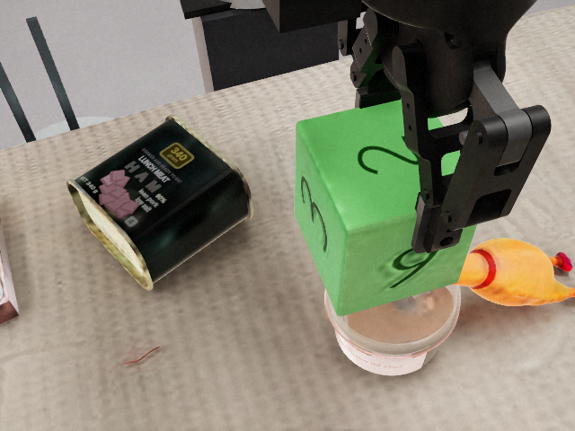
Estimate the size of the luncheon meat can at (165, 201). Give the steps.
True size ≈ 9.2 cm
Edges: (126, 146), (200, 250)
Apparent size = √((200 - 126)² + (250 - 146)²) = 128 px
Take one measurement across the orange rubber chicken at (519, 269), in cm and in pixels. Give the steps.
True size ≈ 4.1 cm
Edges: (509, 305), (527, 242)
Apparent size = √((527 - 509)² + (305 - 242)²) = 66 px
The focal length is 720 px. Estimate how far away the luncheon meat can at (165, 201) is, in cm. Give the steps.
Depth = focal length · true size / apparent size = 720 · 9.2 / 128 = 51.7 cm
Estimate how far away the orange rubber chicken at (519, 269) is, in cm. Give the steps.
Depth = focal length · true size / apparent size = 720 · 4.1 / 66 = 44.7 cm
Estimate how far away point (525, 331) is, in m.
0.466
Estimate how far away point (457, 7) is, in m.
0.233
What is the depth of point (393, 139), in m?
0.342
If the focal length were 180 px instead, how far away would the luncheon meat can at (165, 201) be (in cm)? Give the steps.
Depth = focal length · true size / apparent size = 180 · 9.2 / 128 = 12.9 cm
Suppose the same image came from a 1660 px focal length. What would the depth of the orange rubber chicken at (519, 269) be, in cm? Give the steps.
Depth = focal length · true size / apparent size = 1660 · 4.1 / 66 = 103.1 cm
